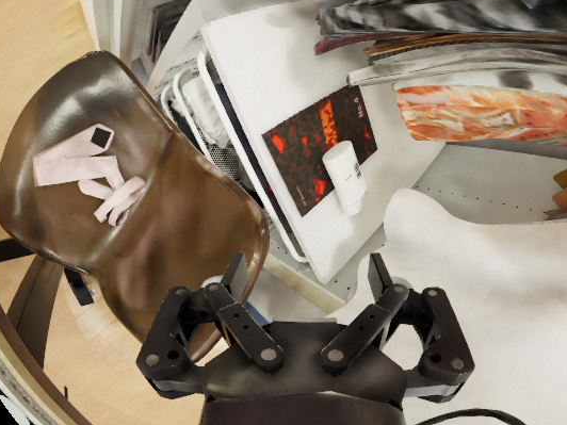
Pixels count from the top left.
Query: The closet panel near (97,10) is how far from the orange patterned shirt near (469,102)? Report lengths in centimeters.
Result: About 67.4cm
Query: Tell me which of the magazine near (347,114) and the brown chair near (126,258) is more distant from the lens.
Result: The brown chair
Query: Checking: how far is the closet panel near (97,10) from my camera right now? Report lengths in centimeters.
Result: About 31.3cm
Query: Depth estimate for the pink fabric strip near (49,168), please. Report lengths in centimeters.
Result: About 38.7cm
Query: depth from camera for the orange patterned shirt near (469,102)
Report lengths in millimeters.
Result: About 239mm
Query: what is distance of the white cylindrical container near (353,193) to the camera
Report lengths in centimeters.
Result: About 41.0cm
